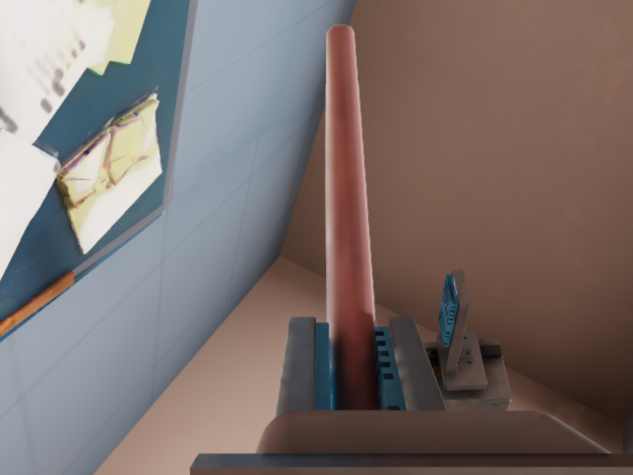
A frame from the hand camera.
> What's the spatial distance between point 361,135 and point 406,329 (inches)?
It's about 2.9 in.
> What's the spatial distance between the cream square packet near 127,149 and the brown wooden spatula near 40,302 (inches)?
It's about 5.3 in.
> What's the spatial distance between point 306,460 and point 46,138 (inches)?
It's about 15.5 in.
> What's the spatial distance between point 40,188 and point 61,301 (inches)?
It's about 66.5 in.
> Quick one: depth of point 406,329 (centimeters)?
12.6 cm.
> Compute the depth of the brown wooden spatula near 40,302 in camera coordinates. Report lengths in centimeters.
About 44.2 cm from the camera.
